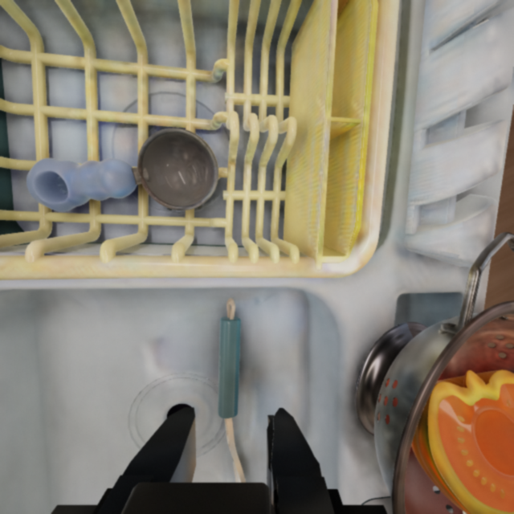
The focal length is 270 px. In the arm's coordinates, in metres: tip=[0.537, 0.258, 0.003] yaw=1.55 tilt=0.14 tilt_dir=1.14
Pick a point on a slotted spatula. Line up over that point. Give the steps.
Slotted spatula: at (227, 373)
Spot straight below the gripper: (229, 379)
Gap right in the image ≈ 0.000 m
Gap up in the image ≈ 0.004 m
Image right, in the arm's axes = (cos(yaw), sin(yaw)) = (cos(1.55), sin(1.55)) = (0.021, 1.000)
Image up, in the arm's axes = (-sin(yaw), cos(yaw)) = (-1.000, 0.021)
Move = gap right * image right + gap up * image up = 0.000 * (0.021, 1.000) + 0.004 * (-1.000, 0.021) = (-0.004, 0.000) m
Goal = tip + move = (0.537, 0.258) + (-0.004, 0.000) = (0.533, 0.258) m
Length of the move = sqrt((-0.004)^2 + 0.000^2) = 0.004 m
Lined up to begin with (within 0.02 m)? 0.004 < 0.02, so yes
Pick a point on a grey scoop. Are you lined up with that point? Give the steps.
Grey scoop: at (194, 168)
Spot straight below the gripper: (229, 379)
Gap right in the image ≈ -0.016 m
Gap up in the image ≈ 0.124 m
Image right, in the arm's axes = (cos(yaw), sin(yaw)) = (cos(1.55), sin(1.55)) = (0.021, 1.000)
Image up, in the arm's axes = (-sin(yaw), cos(yaw)) = (-1.000, 0.021)
Move = gap right * image right + gap up * image up = -0.016 * (0.021, 1.000) + 0.124 * (-1.000, 0.021) = (-0.124, -0.013) m
Goal = tip + move = (0.537, 0.258) + (-0.124, -0.013) = (0.413, 0.245) m
Length of the move = sqrt((-0.124)^2 + (-0.013)^2) = 0.125 m
Lined up (within 0.02 m)? 0.125 >= 0.02, so no
